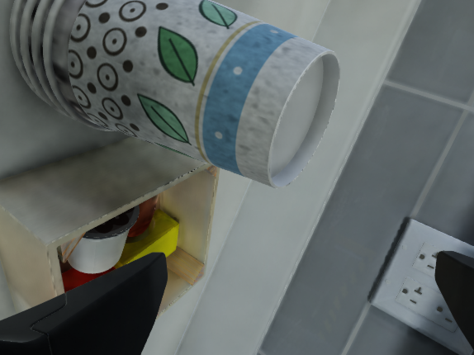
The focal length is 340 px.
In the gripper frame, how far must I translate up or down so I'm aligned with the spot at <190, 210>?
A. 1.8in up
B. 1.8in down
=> B. 1.8in down
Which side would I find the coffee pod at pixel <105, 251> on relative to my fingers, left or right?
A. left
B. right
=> A. left
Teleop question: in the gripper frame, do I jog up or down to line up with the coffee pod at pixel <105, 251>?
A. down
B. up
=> A. down
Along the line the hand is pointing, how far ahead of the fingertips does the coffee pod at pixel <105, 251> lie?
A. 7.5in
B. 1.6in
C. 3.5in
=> C. 3.5in
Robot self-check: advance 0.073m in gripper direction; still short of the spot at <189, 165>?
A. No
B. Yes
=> B. Yes
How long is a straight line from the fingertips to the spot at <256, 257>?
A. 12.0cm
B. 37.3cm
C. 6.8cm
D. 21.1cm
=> B. 37.3cm
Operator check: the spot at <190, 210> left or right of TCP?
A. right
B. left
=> B. left
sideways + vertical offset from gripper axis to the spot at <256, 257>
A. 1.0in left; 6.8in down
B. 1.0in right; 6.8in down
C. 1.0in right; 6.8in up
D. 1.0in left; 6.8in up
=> A. 1.0in left; 6.8in down
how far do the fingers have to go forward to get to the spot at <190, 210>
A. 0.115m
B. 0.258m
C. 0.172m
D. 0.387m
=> C. 0.172m
